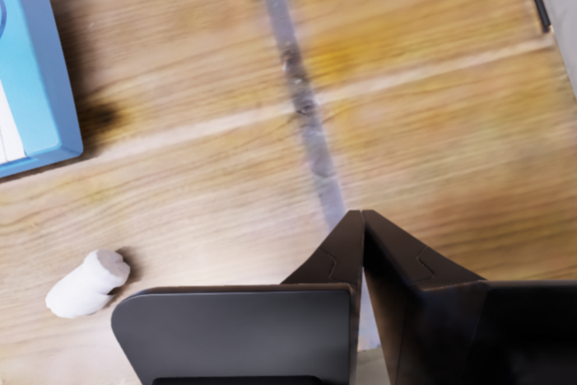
1. I'm wondering whether the small white cylinder is less wide than 0.06 m. True or false?
true
